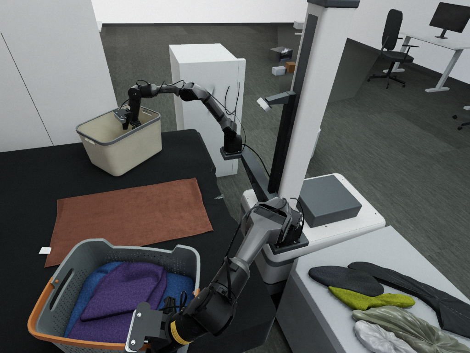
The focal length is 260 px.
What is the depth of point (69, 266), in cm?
72.2
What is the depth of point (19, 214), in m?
1.063
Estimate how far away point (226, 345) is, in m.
0.802
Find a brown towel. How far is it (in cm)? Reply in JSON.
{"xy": [176, 220], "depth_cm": 108.1}
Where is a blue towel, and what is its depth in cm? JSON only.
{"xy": [97, 277], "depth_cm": 76.6}
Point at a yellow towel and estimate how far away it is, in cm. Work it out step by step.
Location: (350, 295)
Opposite edges: (336, 297), (412, 305)
Apparent size = √((412 − 336)² + (305 − 297)²) = 76 px
True size ≈ 29.5 cm
Depth = focal length × true size ÷ apparent size = 260 × 29.5 ÷ 76 = 100.9 cm
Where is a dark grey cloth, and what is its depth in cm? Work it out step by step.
Location: (368, 282)
Opposite edges: (308, 270), (383, 287)
Apparent size = √((383 − 308)² + (287 − 270)²) = 77 px
True size ≈ 30.2 cm
Depth = focal length × true size ÷ apparent size = 260 × 30.2 ÷ 77 = 102.0 cm
